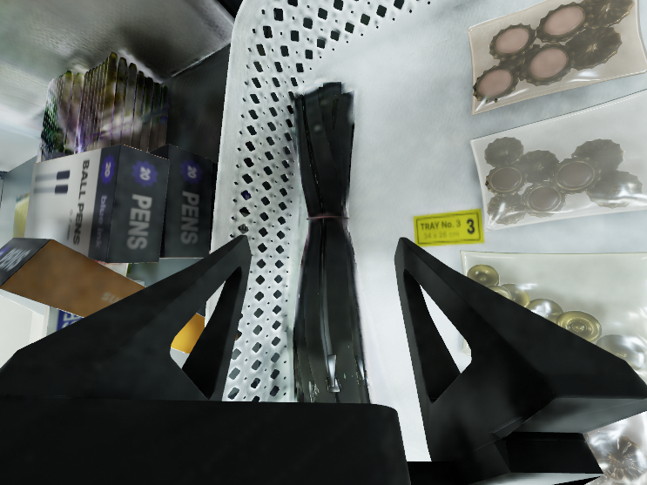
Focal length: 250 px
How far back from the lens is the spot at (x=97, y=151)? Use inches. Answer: 6
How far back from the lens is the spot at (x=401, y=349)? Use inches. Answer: 6
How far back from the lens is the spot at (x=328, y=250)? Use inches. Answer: 7
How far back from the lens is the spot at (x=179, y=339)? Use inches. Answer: 7
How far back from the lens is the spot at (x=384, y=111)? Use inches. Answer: 7
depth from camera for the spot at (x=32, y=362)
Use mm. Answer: 44
